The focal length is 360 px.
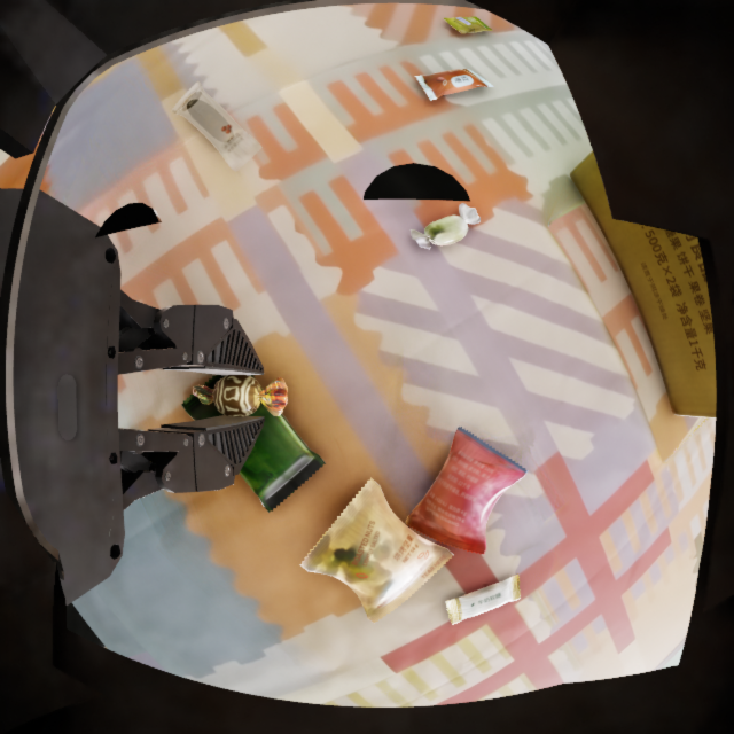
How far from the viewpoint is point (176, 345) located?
0.386ft

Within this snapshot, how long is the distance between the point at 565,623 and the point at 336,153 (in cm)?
42.4

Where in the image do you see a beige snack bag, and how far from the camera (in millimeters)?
(354, 549), 188 millimeters

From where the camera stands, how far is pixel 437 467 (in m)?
0.224

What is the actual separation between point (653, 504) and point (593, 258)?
22.1 centimetres

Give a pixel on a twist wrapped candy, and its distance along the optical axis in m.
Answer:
(444,233), 0.220 m

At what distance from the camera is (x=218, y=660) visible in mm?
203

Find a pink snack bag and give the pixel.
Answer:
[474, 493]

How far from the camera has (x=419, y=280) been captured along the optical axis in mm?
231

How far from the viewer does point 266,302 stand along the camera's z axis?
22.4 cm

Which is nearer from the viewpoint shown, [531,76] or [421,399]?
[421,399]

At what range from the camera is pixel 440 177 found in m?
0.018

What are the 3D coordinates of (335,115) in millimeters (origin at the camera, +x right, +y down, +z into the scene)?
(-25, -198, 236)

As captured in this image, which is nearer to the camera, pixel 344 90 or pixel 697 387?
pixel 697 387

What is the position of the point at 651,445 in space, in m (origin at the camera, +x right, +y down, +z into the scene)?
(0.244, 0.067, 0.238)

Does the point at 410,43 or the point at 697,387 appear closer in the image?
the point at 697,387

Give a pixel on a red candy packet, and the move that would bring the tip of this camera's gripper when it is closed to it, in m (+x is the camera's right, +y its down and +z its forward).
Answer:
[465,77], offset (0.156, -0.262, 0.027)

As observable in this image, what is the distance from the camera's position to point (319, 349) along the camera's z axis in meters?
0.224

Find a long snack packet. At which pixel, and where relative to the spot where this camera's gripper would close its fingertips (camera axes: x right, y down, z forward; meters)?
(234, 145), offset (-0.024, -0.178, 0.014)

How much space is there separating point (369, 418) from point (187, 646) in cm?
24.0

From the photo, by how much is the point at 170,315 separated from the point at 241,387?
8.3 cm

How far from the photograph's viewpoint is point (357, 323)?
0.227 m
